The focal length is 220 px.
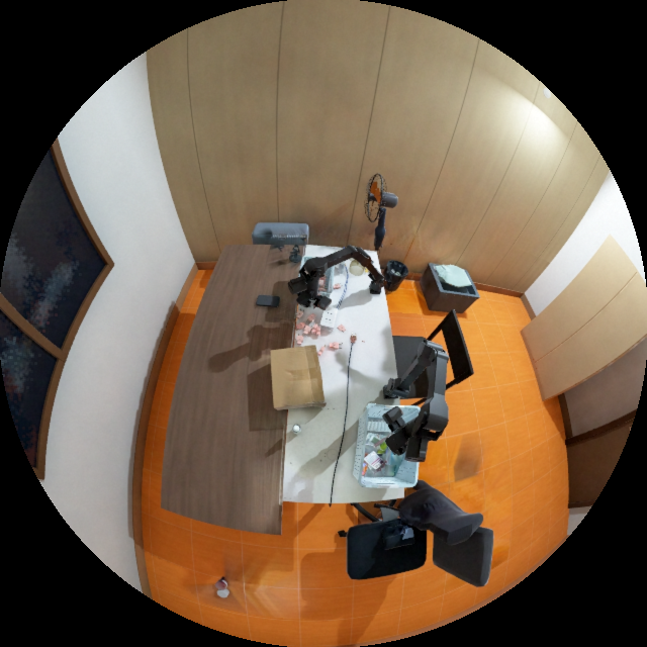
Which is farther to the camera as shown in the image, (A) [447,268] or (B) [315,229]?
(A) [447,268]

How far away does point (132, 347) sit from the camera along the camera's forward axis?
1238mm

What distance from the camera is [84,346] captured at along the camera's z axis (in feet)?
2.483

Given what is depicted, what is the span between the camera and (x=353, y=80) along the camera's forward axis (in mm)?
819

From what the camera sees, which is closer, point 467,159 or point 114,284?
point 114,284

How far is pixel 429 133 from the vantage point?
3.589 ft

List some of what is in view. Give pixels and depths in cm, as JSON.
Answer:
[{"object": "cardboard box", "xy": [286, 372], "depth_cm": 89.8}, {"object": "standing fan", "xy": [379, 234], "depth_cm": 162.0}, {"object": "office chair", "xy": [451, 526], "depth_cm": 53.4}, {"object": "dark storage crate", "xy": [435, 283], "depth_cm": 203.1}, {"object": "black trash bin", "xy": [393, 283], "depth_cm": 215.9}]

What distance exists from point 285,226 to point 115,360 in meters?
1.692

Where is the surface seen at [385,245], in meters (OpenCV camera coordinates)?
(0.609, -0.767, 2.048)

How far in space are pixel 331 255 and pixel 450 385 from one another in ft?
3.266

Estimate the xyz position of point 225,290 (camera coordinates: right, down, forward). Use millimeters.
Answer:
(-583, -196, 1243)

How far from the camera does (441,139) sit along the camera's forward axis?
43.56 inches

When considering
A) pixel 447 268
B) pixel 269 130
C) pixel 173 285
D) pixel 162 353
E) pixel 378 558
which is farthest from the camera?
pixel 447 268

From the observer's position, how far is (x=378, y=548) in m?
0.757

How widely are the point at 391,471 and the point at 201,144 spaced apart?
235.3cm

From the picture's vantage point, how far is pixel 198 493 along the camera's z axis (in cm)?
65.1

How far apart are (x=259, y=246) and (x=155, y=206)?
1015 mm

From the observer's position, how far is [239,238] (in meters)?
1.958
